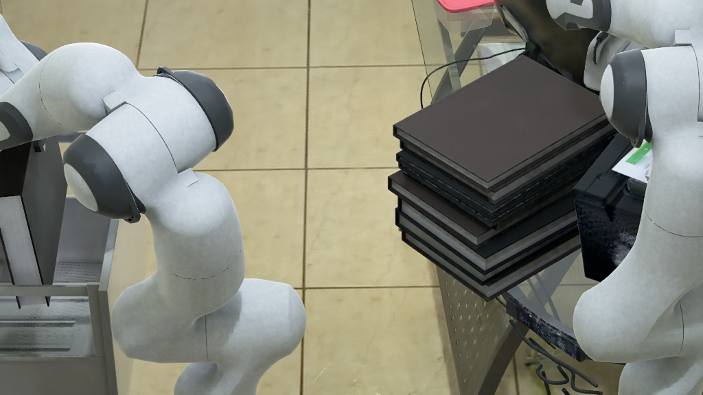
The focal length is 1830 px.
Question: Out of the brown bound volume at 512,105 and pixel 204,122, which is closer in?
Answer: pixel 204,122

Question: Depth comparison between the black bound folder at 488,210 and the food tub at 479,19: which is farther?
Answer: food tub

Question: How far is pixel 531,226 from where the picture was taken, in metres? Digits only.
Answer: 3.0

